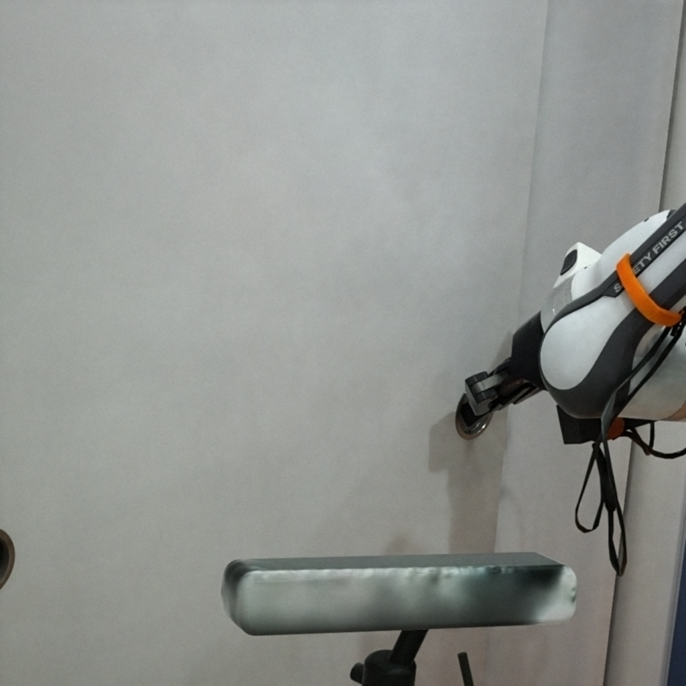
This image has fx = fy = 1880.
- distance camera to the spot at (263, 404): 1.7 meters.
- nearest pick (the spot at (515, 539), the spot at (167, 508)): The spot at (167, 508).
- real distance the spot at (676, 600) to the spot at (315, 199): 0.9 meters.
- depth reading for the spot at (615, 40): 2.0 meters.
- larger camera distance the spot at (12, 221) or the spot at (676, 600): The spot at (676, 600).
